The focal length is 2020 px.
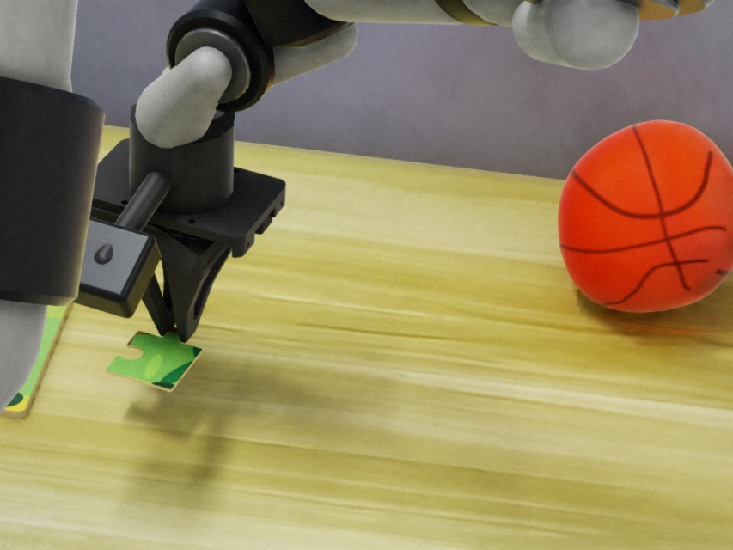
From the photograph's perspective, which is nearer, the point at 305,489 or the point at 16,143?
the point at 16,143

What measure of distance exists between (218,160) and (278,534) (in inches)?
7.98

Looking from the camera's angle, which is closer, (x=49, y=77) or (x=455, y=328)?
(x=49, y=77)

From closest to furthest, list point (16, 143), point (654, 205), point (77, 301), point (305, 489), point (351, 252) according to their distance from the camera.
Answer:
point (16, 143) < point (77, 301) < point (305, 489) < point (654, 205) < point (351, 252)

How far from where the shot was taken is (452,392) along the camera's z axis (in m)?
1.20

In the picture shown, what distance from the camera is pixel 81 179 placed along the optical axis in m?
0.59

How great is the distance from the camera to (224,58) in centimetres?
101.8

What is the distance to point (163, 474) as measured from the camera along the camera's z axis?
1117 mm

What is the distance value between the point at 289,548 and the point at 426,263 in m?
0.28

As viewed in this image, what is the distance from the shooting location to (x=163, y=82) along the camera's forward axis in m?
1.04

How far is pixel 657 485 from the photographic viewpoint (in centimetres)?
114.1

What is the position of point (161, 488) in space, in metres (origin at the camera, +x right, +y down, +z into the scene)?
(-0.112, 0.117, 1.108)

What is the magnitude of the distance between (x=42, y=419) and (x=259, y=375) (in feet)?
0.43

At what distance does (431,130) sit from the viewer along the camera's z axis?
1.39 m

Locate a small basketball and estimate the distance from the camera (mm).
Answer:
[652,217], 1197 mm

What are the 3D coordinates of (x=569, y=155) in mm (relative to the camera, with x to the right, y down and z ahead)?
(139, -81, 1387)

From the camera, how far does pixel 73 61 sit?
4.550 feet

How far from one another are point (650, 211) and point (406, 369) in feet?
0.57
